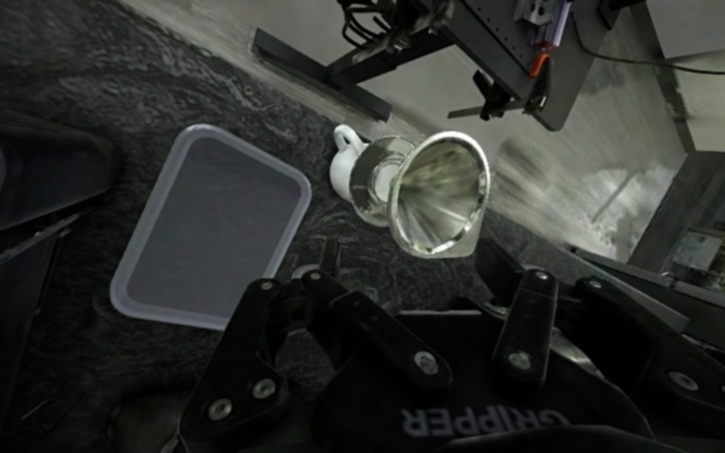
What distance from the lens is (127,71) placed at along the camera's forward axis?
0.241 meters

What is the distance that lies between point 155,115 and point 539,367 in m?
0.340

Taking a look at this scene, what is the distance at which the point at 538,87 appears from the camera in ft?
1.609

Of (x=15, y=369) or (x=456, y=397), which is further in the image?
(x=15, y=369)

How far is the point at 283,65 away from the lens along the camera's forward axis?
3.273 ft

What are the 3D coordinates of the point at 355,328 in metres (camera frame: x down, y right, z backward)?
(0.032, -0.002, -0.083)

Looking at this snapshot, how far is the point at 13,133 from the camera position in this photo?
0.132m

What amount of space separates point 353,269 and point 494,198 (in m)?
1.755

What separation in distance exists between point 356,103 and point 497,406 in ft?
4.082

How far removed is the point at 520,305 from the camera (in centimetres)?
9.0

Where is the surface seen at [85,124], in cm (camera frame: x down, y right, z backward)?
(-9.1, -24.5, -23.8)

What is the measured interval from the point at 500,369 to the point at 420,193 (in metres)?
0.229

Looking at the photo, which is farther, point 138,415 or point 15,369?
point 138,415

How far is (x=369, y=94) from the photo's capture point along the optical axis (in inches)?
46.50

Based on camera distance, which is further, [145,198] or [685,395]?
[145,198]

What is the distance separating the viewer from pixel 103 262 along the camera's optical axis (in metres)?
0.274

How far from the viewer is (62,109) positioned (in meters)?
0.230
